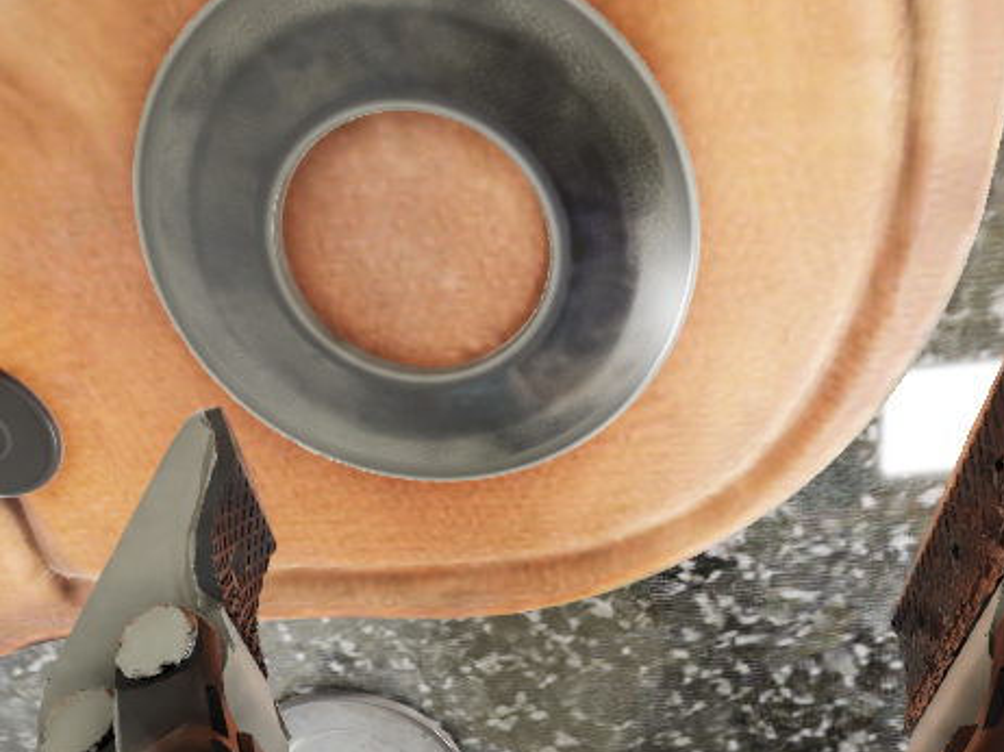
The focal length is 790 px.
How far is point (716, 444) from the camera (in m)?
0.213
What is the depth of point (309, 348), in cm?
20.2
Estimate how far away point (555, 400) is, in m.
0.205
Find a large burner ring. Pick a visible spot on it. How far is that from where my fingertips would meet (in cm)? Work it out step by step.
Where the fingertips would meet: pixel (592, 376), depth ≈ 13.4 cm
Large burner ring: pixel (624, 311), depth ≈ 19.3 cm
Ahead = object depth − fingertip depth = 19.3 − 13.4 = 5.9 cm
Right of the fingertips ≈ 1.1 cm
Down from the fingertips ≈ -1.3 cm
Straight-line distance = √(ahead² + right² + down²) = √(5.9² + 1.1² + (-1.3)²) = 6.1 cm
